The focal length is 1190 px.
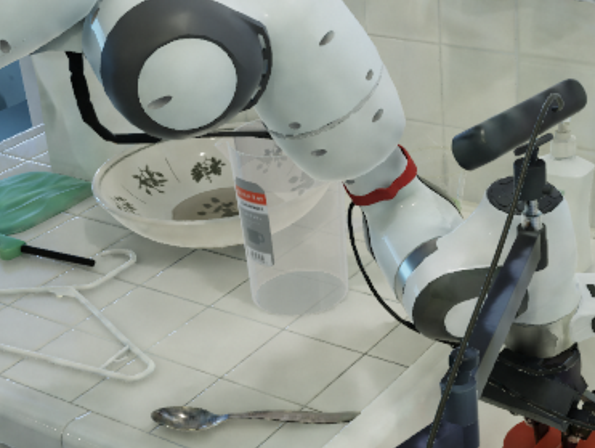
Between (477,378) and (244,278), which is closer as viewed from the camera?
(477,378)

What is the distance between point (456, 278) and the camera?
1.07 metres

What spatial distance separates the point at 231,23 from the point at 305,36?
0.08 metres

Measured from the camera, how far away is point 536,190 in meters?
0.95

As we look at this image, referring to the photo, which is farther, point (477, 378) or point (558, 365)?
point (558, 365)

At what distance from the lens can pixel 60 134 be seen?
1.78 metres

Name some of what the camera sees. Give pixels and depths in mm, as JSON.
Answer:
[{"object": "silver spoon", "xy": [162, 415], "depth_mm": 1195}]

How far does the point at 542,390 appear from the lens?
112.3 centimetres

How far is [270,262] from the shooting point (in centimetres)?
134.4

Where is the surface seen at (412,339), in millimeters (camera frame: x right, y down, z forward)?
(128, 128, 1302)

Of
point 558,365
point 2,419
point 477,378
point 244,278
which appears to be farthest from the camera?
point 244,278

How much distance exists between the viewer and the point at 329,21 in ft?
2.96

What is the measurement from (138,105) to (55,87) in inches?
38.16

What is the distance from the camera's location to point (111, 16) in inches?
33.04

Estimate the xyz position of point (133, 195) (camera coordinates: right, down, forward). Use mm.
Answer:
(-225, -40, 1656)

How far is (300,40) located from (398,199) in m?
0.30

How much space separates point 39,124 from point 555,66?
95.8cm

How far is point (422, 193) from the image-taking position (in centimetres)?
116.1
